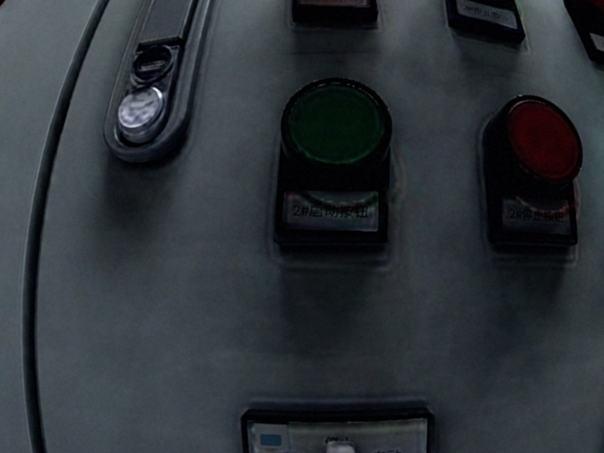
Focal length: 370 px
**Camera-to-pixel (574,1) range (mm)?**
about 108 mm

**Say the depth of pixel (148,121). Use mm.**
about 101 mm

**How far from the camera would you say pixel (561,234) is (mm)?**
about 88 mm

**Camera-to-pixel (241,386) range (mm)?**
about 91 mm

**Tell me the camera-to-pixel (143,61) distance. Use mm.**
about 108 mm

